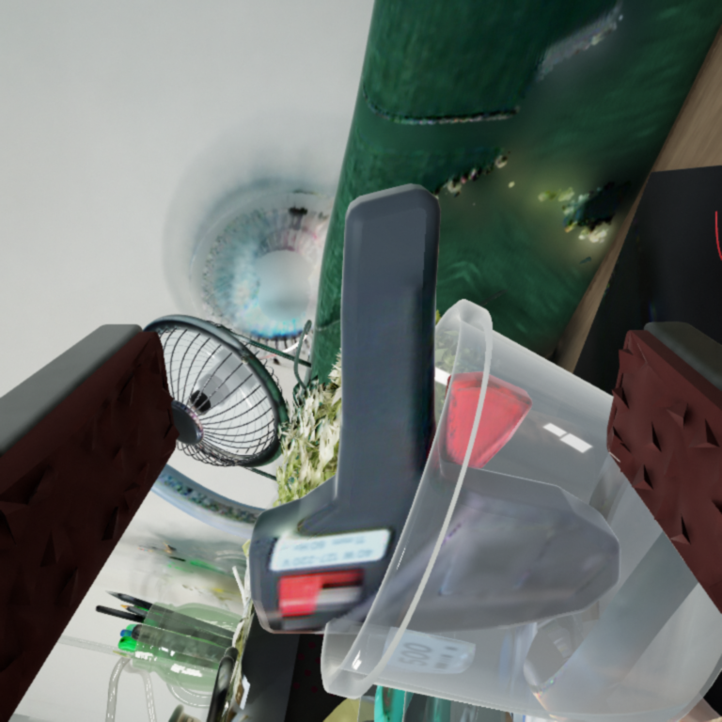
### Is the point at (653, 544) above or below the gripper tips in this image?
Below.

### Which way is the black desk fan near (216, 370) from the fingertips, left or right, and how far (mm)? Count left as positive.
+113

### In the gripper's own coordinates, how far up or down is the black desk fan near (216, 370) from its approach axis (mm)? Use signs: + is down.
+132

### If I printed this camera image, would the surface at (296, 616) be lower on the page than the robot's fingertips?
Yes.

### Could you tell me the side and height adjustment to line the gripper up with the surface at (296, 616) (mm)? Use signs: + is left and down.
+26, +110

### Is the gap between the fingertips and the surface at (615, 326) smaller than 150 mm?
No.

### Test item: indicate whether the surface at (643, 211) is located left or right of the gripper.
right

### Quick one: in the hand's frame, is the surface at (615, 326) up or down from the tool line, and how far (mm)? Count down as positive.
+60

